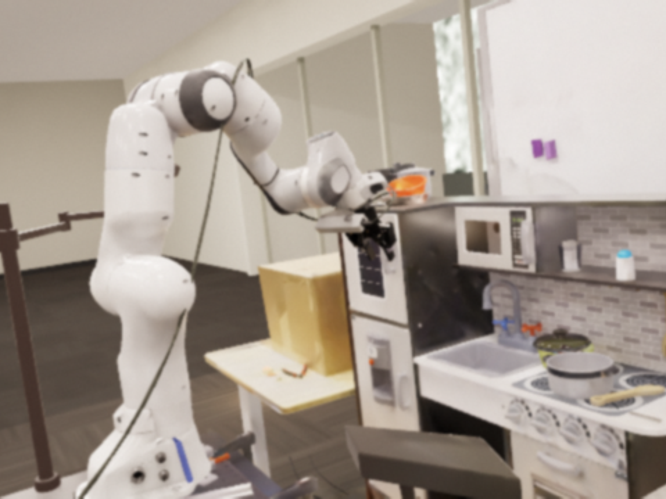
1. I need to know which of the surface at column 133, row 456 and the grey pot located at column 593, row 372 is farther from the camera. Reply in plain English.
That would be the grey pot located at column 593, row 372.
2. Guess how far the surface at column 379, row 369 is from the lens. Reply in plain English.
That's 1856 mm.
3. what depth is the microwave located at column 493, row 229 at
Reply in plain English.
The depth is 1601 mm.
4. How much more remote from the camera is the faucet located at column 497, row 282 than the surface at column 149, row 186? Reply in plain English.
Approximately 567 mm.
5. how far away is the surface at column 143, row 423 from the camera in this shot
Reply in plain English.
That's 1090 mm.
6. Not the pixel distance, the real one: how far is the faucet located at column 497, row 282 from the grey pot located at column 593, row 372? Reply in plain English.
415 mm or so.
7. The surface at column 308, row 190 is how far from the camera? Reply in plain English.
Depth: 1427 mm.
